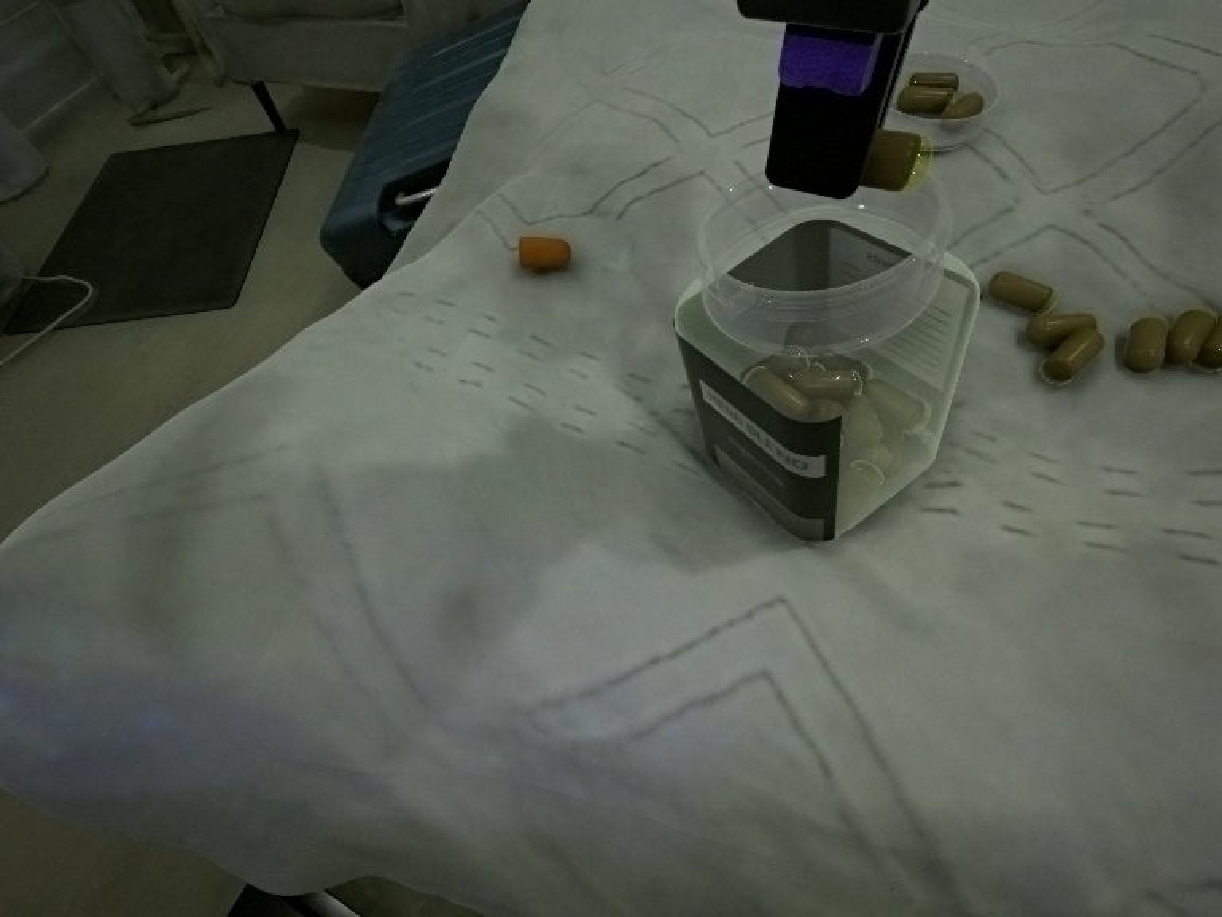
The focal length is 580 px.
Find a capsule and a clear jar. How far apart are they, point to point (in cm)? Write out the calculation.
Capsule: pixel (887, 155), depth: about 13.0 cm
Clear jar: pixel (823, 300), depth: about 13.6 cm
Offset across the image: about 3.3 cm
Depth offset = 13.6 - 13.0 = 0.6 cm
Straight-line distance = sqrt(offset across the image^2 + depth offset^2) = sqrt(3.3^2 + 0.6^2) = 3.4 cm
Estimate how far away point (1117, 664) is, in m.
0.173
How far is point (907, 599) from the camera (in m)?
0.191
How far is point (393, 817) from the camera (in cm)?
20.3
